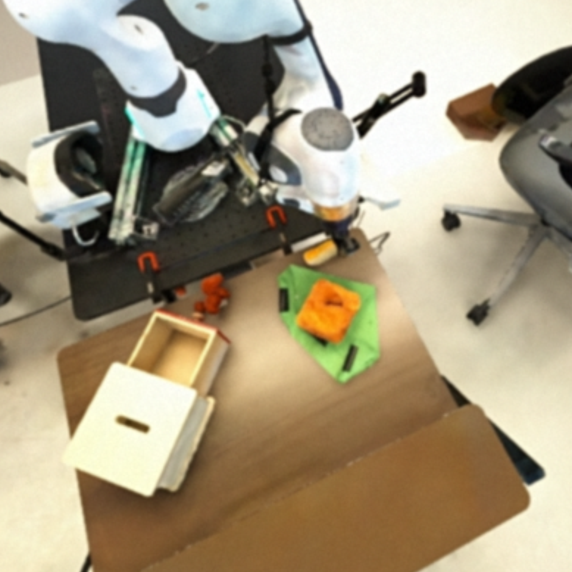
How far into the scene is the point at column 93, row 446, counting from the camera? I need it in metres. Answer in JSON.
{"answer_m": 0.71}
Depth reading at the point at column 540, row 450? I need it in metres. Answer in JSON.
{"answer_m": 1.32}
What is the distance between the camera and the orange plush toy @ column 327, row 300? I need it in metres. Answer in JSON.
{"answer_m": 0.79}
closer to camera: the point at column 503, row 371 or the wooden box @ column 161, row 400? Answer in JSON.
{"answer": "wooden box @ column 161, row 400"}
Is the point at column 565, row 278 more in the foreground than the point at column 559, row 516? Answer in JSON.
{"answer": false}
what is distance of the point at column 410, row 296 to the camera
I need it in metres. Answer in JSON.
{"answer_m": 1.56}
